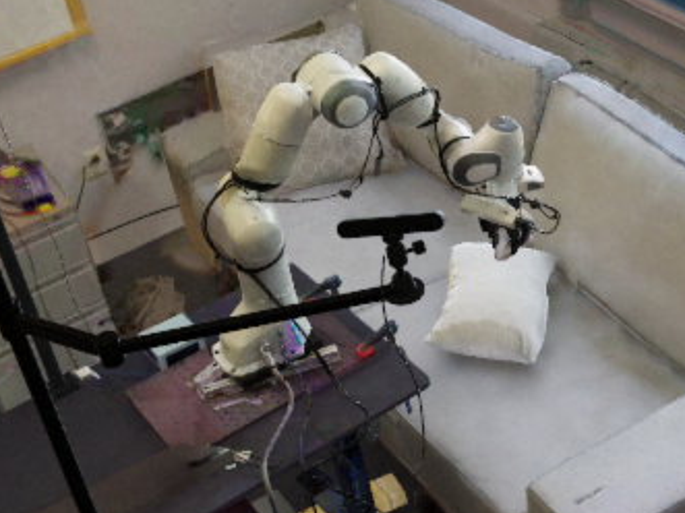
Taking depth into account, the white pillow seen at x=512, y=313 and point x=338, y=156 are 1.02 m apart.
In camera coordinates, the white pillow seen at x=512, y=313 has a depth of 3.57 m.
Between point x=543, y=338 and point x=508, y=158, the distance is 0.62 m.
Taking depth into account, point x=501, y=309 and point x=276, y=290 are 0.69 m apart.
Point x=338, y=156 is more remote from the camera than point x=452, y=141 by 1.20 m.
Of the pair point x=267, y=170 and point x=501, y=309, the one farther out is point x=501, y=309.
